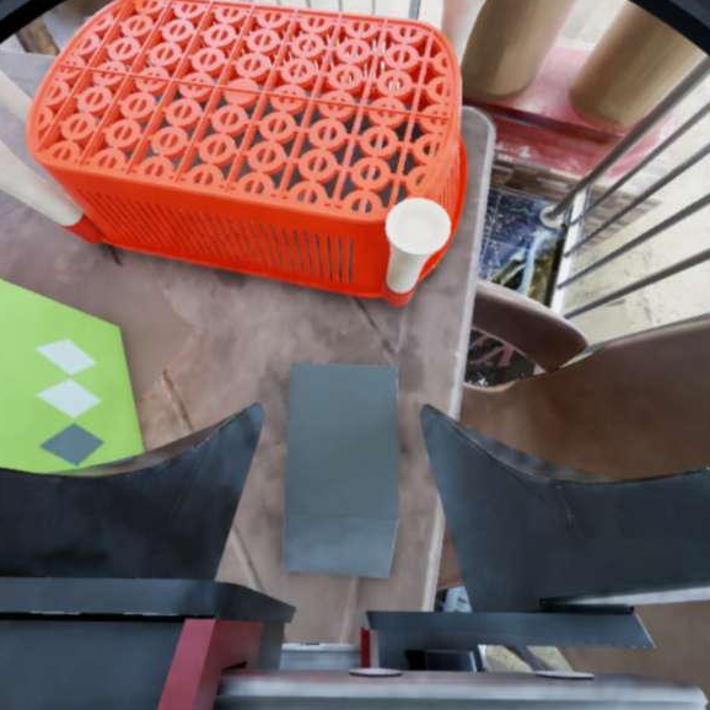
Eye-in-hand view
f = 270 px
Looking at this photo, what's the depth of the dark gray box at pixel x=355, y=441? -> Approximately 5.9 inches.
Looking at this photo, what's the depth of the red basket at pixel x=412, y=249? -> Approximately 5.0 inches.
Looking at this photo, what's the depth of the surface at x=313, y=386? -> Approximately 6.2 inches.
